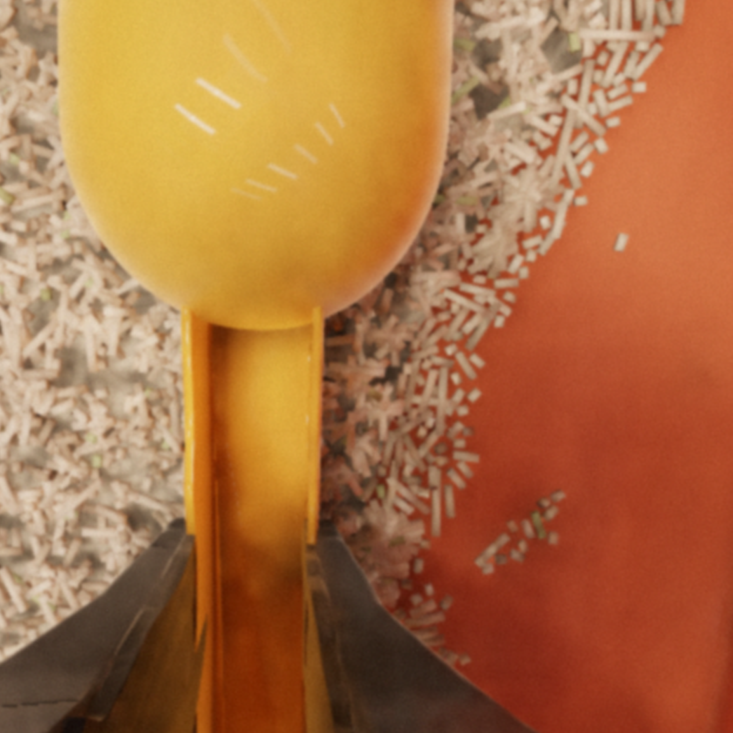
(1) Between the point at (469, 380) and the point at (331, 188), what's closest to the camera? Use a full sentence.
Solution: Measured from the camera, the closer of the point at (469, 380) and the point at (331, 188) is the point at (331, 188).
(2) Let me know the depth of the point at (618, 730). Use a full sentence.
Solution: The camera sees the point at (618, 730) at a depth of 17.0 cm.
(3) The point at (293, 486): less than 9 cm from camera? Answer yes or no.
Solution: No.
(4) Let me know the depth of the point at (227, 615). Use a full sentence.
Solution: The estimated depth of the point at (227, 615) from the camera is 14.2 cm.
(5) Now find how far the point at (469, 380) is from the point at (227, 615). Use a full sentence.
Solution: From the point at (227, 615) to the point at (469, 380) it is 6.2 cm.
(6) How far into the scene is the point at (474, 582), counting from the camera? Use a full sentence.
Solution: Along the camera's viewing axis, the point at (474, 582) is 16.3 cm out.
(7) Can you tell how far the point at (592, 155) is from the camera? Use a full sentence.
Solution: In camera coordinates, the point at (592, 155) has a depth of 15.1 cm.
